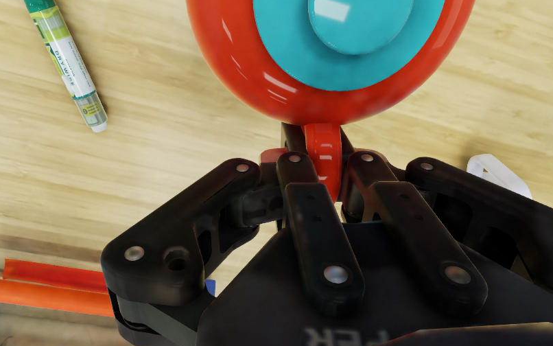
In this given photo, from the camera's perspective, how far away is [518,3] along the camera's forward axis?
0.298m

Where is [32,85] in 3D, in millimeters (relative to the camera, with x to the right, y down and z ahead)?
(-200, -72, 293)

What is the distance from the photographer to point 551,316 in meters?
0.082

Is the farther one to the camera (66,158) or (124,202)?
(124,202)

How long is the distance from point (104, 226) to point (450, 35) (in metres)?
0.355

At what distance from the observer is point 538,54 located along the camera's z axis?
0.321m

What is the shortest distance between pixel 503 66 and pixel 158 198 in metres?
0.326

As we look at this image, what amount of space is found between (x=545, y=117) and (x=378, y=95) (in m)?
0.303

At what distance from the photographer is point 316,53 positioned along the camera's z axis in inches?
4.49

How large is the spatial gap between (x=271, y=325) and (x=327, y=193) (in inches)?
1.63

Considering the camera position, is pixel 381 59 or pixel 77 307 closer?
pixel 381 59

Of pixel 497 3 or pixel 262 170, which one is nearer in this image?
pixel 262 170

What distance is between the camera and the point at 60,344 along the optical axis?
0.405 m

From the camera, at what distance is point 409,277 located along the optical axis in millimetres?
89

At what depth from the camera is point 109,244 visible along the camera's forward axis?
88 millimetres

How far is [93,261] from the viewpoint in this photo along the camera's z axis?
0.398 meters

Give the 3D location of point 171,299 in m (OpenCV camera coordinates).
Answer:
(-0.024, 0.028, 0.084)
